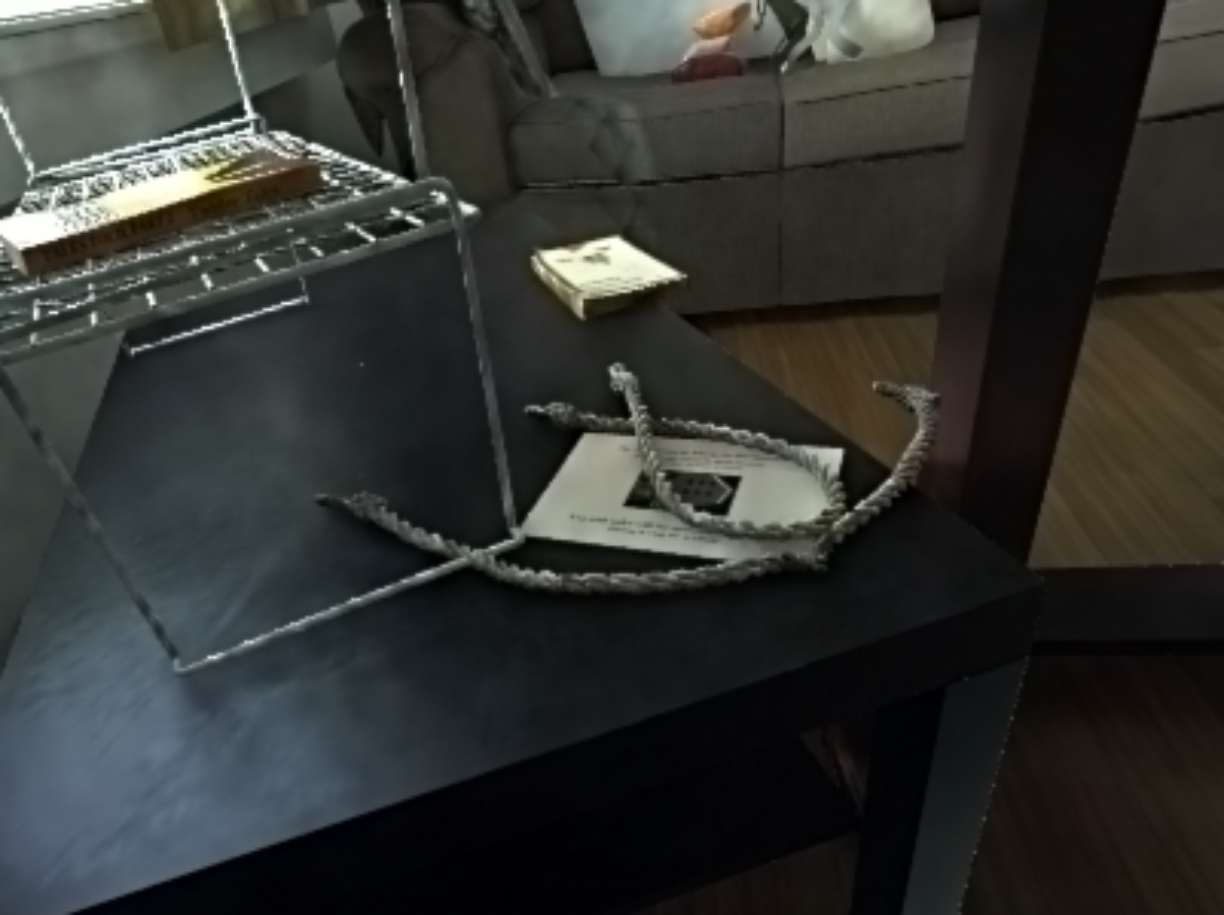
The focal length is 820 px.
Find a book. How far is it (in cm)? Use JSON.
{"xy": [44, 251], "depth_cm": 45.3}
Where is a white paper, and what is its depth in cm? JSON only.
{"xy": [624, 504], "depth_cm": 51.6}
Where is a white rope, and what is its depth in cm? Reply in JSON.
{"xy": [917, 398], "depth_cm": 57.4}
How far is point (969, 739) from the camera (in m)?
0.462
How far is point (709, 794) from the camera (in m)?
0.607
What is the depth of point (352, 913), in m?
0.579
